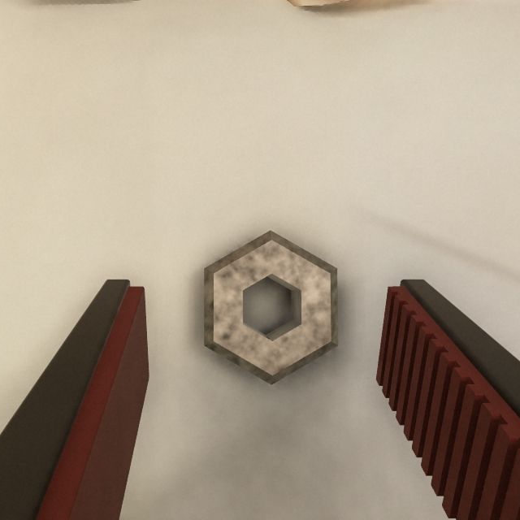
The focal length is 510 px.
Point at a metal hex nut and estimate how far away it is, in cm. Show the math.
Pixel: (309, 291)
Edges: (270, 230), (270, 384)
Apparent span = 384 − 230 = 154 px
Physical span ≈ 3.5 cm
Distance from the camera = focal length × physical span ÷ apparent span = 510 × 3.5 ÷ 154 = 11.6 cm
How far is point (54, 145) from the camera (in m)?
0.13
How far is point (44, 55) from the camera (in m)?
0.13
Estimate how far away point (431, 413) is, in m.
0.08
